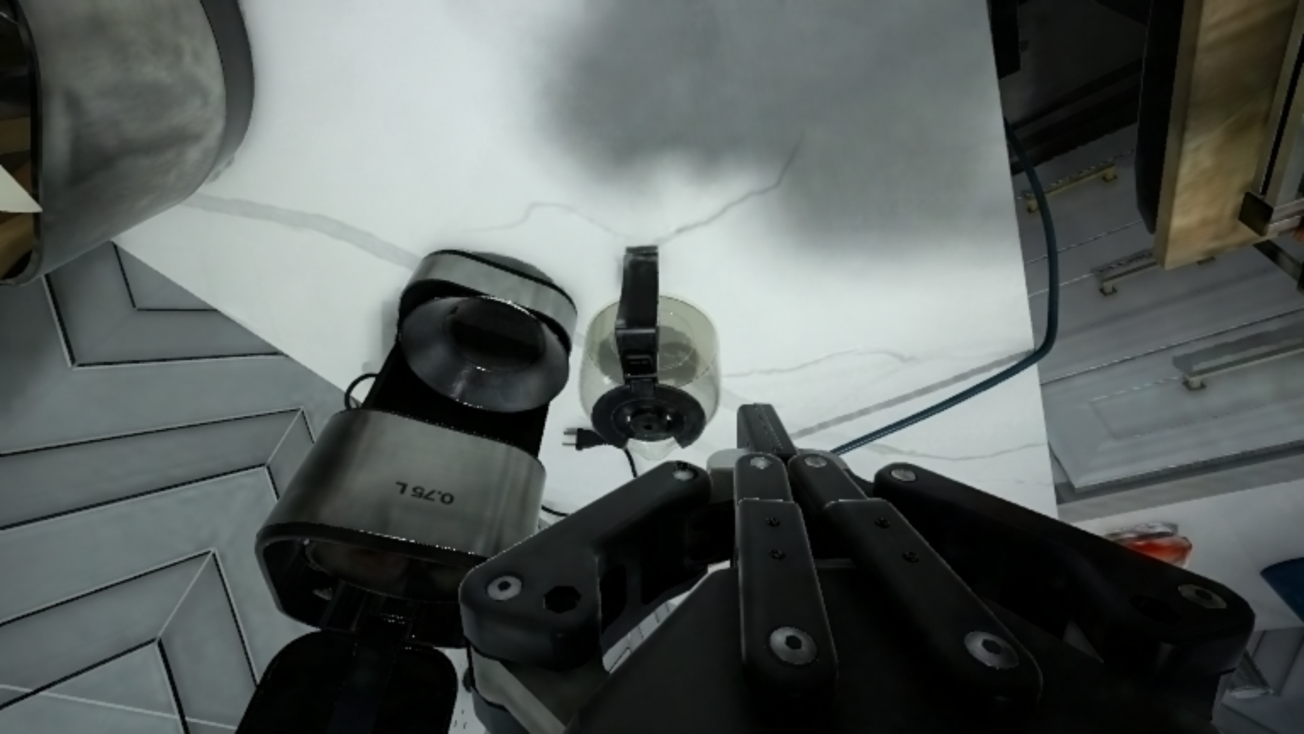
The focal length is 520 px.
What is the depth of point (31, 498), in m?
0.349
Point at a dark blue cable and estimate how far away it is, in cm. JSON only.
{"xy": [1046, 221], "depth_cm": 57.0}
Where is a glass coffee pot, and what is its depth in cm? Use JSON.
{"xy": [659, 349], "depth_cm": 40.2}
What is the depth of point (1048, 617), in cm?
10.3
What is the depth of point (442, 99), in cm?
34.6
